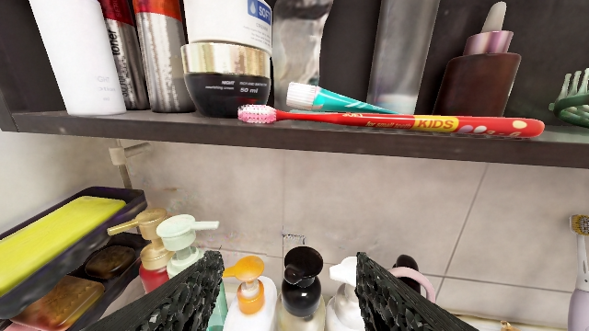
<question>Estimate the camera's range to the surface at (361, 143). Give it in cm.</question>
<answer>12.6</answer>
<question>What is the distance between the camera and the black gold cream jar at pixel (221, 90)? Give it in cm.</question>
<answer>14.8</answer>
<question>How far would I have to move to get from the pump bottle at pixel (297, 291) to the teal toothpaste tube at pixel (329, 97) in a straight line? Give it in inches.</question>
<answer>7.7</answer>
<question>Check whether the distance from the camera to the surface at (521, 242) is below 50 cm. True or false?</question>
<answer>True.</answer>
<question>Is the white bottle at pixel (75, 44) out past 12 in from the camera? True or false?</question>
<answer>False.</answer>
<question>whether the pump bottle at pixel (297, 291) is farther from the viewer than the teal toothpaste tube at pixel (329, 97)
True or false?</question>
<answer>True.</answer>
